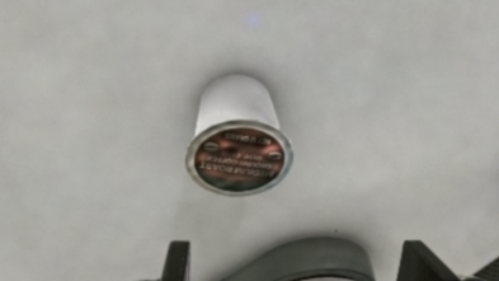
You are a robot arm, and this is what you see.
(1) Find: distance between gripper tips and the white coffee pod. Answer in m. A rough figure will do. Digits only.
Solution: 0.05
(2) So if I just push forward from here, do I pass within 0.03 metres of the surface at 178,134? (yes/no)
Solution: no
(3) Does the end effector need a leftward or rightward shift to align with the surface at 141,225?
Solution: left
